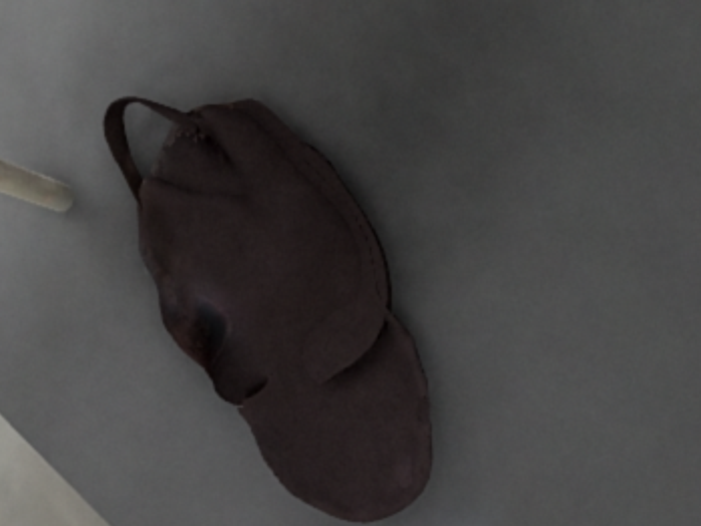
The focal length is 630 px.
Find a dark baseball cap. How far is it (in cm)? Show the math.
Position in the image: (280, 229)
Edge pixels: (211, 104), (353, 521)
Apparent size = sqrt((353 - 211)^2 + (521 - 104)^2) = 441 px
Physical size ≈ 26.9 cm
Distance from the camera = focal length * physical size / apparent size = 630 * 26.9 / 441 = 38.4 cm
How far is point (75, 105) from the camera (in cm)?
47.6
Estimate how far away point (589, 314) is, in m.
0.35
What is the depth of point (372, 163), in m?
0.40
